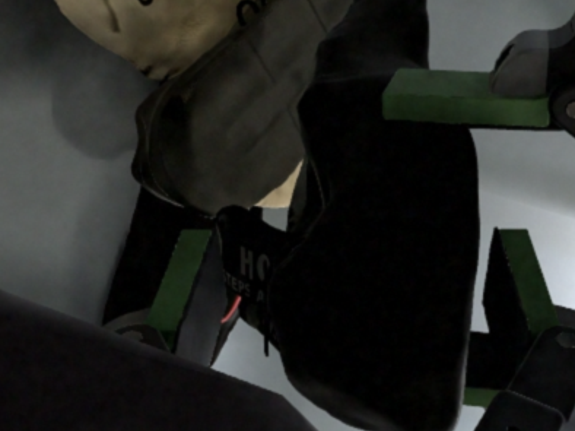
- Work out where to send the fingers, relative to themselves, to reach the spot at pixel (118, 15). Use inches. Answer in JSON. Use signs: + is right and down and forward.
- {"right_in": -5.1, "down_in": -0.2, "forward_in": 8.4}
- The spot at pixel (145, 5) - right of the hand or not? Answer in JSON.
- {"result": false}
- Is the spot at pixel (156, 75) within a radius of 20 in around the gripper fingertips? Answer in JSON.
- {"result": true}
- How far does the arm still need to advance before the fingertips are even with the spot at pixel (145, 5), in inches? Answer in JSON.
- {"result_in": 9.2}
